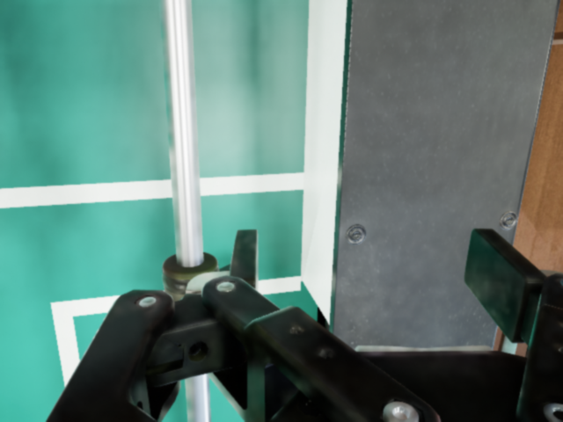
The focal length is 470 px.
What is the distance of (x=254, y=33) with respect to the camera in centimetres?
32.0

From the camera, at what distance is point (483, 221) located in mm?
276

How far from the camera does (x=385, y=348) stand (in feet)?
0.331

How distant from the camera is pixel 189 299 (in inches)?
4.85

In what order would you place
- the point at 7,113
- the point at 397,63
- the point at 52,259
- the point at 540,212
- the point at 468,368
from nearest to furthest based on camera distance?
the point at 468,368, the point at 397,63, the point at 7,113, the point at 52,259, the point at 540,212

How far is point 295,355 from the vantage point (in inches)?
3.42

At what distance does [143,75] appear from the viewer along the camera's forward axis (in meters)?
0.311

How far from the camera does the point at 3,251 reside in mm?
326

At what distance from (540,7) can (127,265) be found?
308 millimetres

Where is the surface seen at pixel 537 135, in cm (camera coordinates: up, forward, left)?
(20.7, 129.5, -70.7)

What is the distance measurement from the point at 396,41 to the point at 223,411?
0.341 metres

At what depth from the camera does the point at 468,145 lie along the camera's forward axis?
25.6 cm

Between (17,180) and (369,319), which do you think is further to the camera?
(17,180)

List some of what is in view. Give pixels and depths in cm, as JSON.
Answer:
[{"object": "foosball rod", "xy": [180, 17], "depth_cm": 23.0}]

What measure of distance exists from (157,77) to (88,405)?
26.8cm

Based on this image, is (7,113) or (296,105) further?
(296,105)

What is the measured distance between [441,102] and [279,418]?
204 millimetres

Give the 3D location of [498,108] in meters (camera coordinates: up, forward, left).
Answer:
(0.055, 0.253, -0.117)
